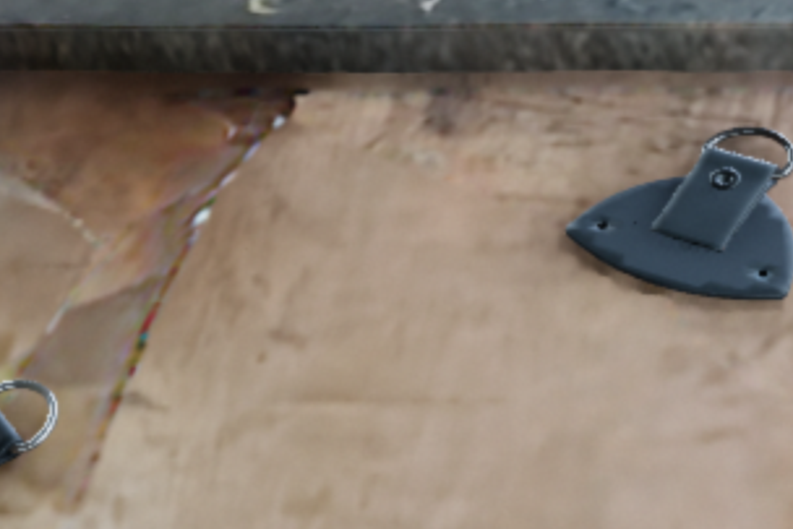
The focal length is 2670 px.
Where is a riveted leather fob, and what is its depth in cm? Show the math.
Position in the image: (703, 256)
Opposite edges: (587, 210), (784, 214)
Size in the image = √((784 − 587)² + (214 − 210)²) = 197 px
Real size ≈ 4.3 cm
Depth = focal length × real size ÷ size in the image = 2670 × 4.3 ÷ 197 = 58.3 cm
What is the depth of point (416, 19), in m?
0.62
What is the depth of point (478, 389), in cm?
55.0
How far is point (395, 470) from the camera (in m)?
0.54
